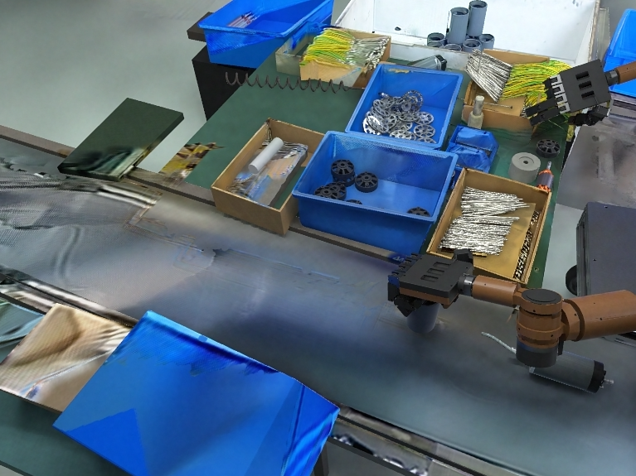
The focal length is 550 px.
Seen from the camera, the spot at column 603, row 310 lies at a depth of 3.5 feet.
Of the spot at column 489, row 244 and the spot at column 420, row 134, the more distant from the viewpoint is the spot at column 420, row 134.
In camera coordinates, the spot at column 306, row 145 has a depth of 6.0 feet.
